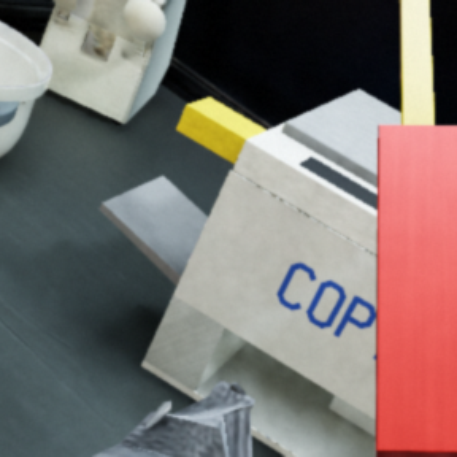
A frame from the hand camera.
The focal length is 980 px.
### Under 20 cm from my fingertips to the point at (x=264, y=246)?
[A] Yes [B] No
[B]

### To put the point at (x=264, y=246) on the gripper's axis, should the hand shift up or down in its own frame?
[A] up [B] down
[B]

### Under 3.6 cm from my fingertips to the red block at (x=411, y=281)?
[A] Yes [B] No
[A]

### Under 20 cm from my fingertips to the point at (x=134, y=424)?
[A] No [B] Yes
[A]

